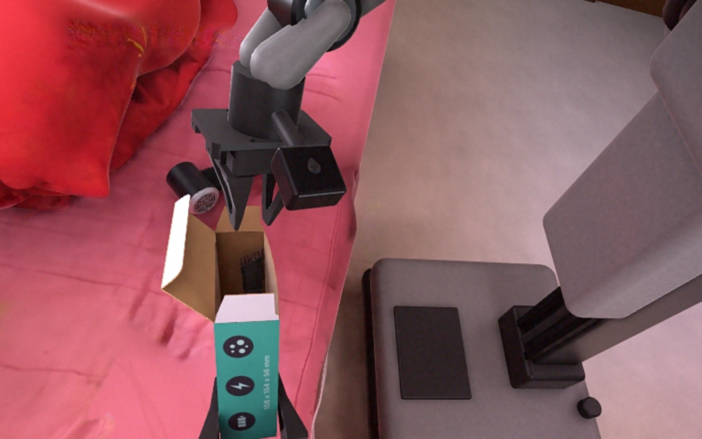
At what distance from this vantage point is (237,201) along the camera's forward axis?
0.403 m

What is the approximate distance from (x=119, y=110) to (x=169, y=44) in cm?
20.7

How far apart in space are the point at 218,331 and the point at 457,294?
0.797 metres

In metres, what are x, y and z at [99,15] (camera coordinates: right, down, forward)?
(-0.353, -0.287, 0.681)

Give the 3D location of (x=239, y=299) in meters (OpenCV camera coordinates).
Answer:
(-0.093, 0.067, 0.405)

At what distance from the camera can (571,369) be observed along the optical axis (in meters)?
0.980

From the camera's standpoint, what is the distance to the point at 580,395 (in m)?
1.044

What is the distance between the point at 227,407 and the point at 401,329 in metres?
0.634

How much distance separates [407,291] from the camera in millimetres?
1111

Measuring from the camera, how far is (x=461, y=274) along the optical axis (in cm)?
115.6

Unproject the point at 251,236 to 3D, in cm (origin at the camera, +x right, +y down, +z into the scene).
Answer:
(-11.4, 1.9, 55.9)

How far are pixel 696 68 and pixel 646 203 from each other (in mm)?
148

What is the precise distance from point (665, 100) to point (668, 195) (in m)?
0.095

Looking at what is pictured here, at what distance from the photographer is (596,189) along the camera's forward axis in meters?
0.606

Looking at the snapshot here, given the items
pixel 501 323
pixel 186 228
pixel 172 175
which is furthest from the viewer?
pixel 501 323

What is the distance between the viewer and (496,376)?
1.037 m

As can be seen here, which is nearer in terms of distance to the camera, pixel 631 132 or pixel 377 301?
pixel 631 132

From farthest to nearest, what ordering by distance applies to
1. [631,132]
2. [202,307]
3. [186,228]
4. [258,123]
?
[631,132]
[186,228]
[202,307]
[258,123]

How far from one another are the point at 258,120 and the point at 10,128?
421 millimetres

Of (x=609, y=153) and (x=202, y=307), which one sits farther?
(x=609, y=153)

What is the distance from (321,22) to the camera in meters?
0.335

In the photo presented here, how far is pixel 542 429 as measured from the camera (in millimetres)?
993

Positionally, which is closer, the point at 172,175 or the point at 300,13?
the point at 300,13
